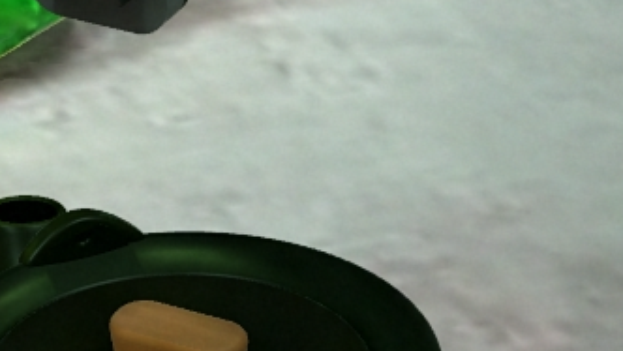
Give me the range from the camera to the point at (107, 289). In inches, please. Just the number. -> 14.5
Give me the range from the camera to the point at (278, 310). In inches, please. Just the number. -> 14.3
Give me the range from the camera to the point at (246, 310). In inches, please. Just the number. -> 14.3
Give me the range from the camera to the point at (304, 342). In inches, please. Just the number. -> 13.9
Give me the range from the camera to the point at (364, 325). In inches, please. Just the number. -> 14.2
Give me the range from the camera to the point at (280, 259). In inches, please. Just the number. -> 14.8
